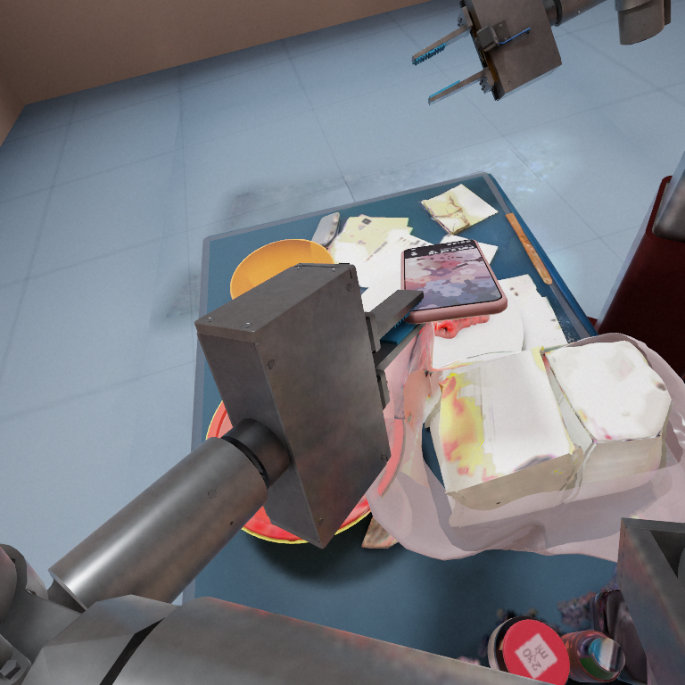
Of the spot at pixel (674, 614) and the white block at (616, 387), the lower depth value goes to the spot at pixel (674, 614).
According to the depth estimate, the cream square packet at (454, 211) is 81.3 cm from the camera.
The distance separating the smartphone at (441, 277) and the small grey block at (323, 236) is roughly 47.1 cm.
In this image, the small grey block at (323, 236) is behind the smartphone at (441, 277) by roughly 43.4 cm.
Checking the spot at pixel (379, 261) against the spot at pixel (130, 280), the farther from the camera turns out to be the spot at pixel (130, 280).
